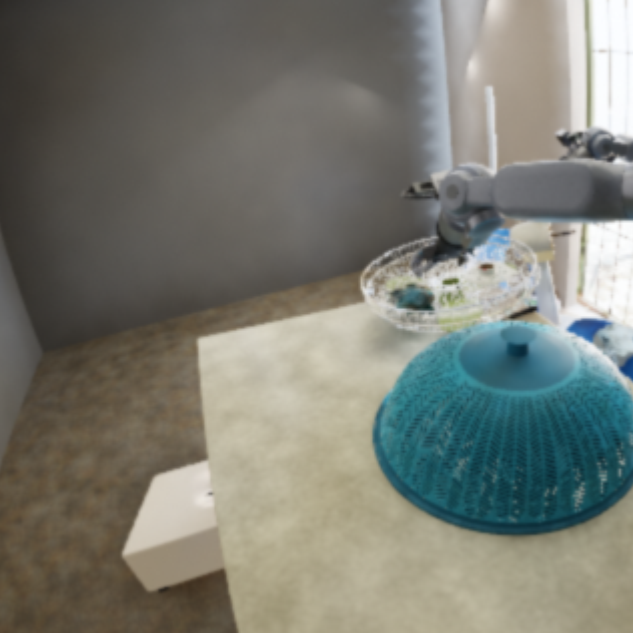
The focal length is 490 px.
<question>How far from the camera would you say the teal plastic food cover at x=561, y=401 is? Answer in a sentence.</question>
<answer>The scene depth at the teal plastic food cover at x=561, y=401 is 612 mm.</answer>
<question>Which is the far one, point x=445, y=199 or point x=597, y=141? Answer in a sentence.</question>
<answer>Measured from the camera, the farther of point x=445, y=199 and point x=597, y=141 is point x=597, y=141.</answer>
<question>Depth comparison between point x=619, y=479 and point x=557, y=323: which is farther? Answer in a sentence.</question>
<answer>As for point x=619, y=479 and point x=557, y=323, the farther away is point x=557, y=323.</answer>
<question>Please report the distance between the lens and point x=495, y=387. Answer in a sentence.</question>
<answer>From the viewpoint of this photo, point x=495, y=387 is 657 mm away.</answer>
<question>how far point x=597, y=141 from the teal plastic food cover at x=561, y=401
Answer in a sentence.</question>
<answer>The teal plastic food cover at x=561, y=401 lies at a distance from point x=597, y=141 of about 782 mm.</answer>
